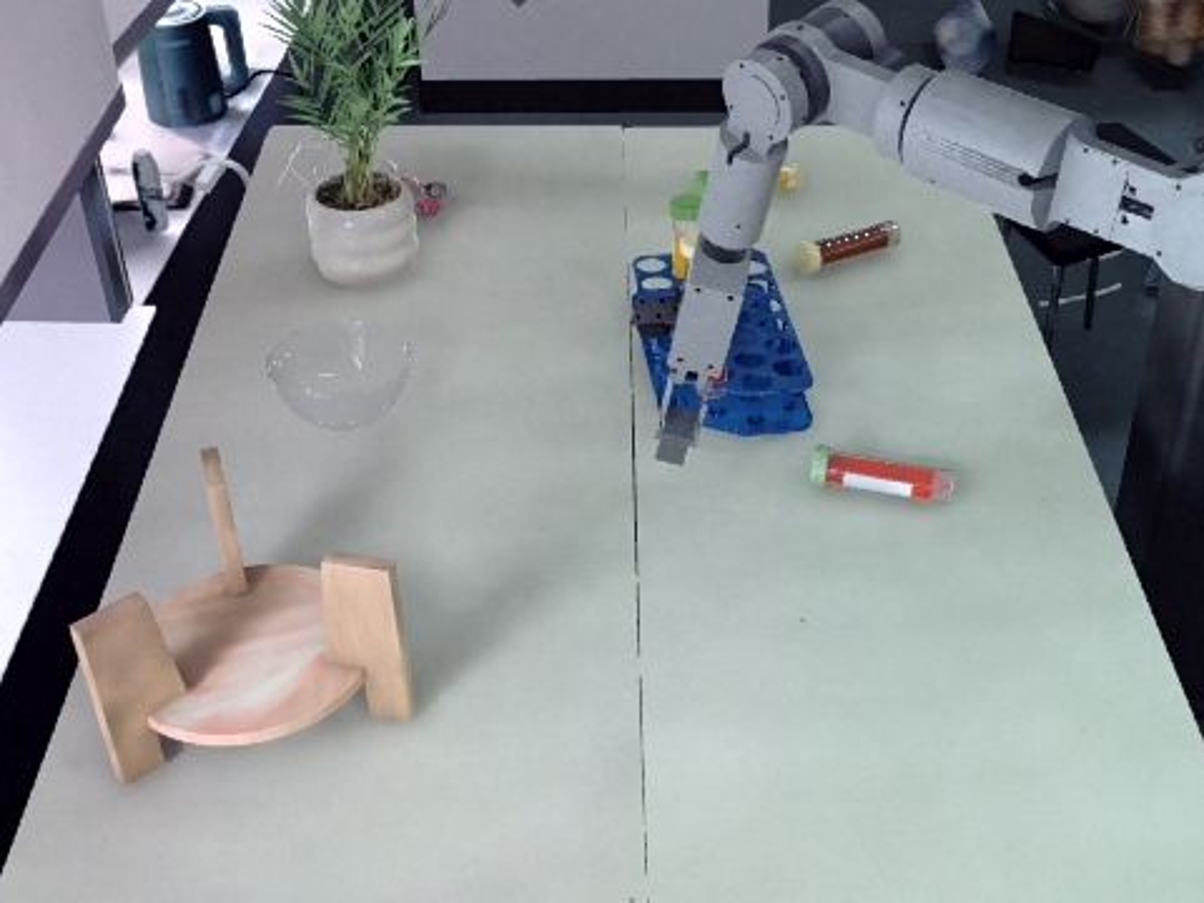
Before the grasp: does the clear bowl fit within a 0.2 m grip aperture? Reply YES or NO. YES
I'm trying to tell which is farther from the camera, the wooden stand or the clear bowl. clear bowl
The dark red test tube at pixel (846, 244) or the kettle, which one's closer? dark red test tube
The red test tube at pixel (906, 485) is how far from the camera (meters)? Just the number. 1.33
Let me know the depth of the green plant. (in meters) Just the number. 1.56
